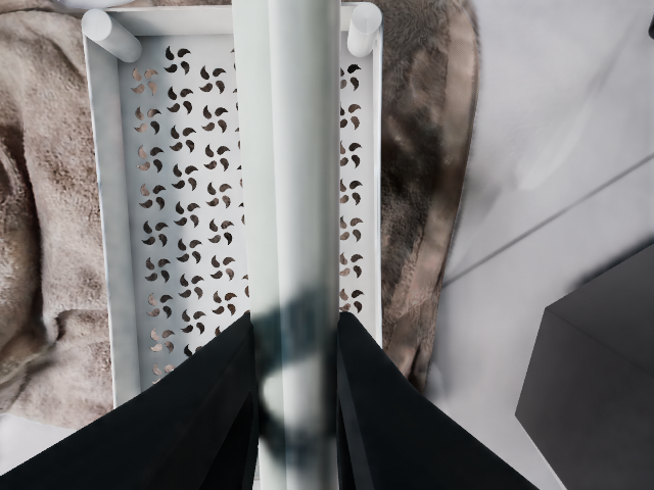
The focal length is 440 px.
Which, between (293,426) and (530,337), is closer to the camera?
(293,426)

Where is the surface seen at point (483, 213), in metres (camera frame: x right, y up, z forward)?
(0.125, 0.025, 0.349)

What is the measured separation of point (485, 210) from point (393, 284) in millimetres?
96

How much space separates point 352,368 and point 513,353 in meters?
0.352

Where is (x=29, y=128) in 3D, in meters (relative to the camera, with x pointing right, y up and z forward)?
(-0.224, 0.088, 0.329)

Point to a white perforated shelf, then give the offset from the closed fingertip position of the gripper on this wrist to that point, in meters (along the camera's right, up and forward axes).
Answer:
[193,31], offset (-0.088, 0.169, 0.221)

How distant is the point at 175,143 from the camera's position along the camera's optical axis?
323 millimetres

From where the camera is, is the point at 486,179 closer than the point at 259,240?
No

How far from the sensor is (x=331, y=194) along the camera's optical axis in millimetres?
67

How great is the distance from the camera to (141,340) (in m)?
0.337

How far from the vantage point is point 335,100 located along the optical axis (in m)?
0.064

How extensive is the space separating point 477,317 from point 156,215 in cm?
26.7

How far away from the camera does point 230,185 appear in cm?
32.8

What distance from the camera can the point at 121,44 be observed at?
0.941 ft

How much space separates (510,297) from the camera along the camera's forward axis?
358 mm

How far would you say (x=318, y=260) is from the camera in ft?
0.222

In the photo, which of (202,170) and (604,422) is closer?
(604,422)

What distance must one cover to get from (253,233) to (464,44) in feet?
1.067
